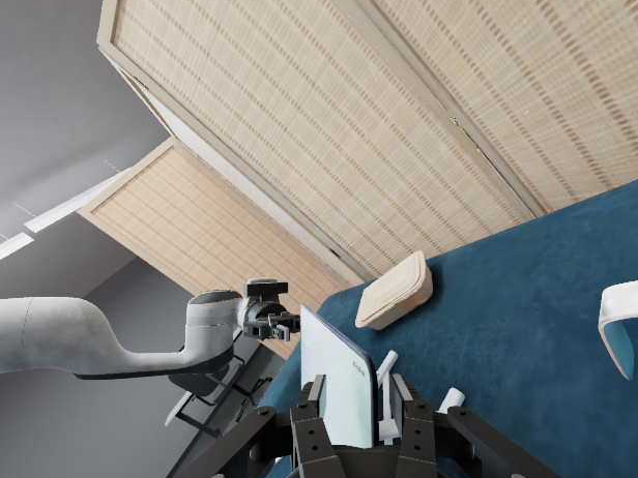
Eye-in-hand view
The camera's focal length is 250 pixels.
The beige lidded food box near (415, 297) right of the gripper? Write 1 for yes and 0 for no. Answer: 1
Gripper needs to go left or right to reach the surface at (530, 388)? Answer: right
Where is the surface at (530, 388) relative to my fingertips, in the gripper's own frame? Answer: 16.1 cm right; 2.7 cm down; 6.2 cm forward
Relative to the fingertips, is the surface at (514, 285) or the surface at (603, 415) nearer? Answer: the surface at (603, 415)
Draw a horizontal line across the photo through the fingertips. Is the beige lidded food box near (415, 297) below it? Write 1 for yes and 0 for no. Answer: 0
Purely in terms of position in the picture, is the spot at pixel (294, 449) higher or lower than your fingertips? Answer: lower
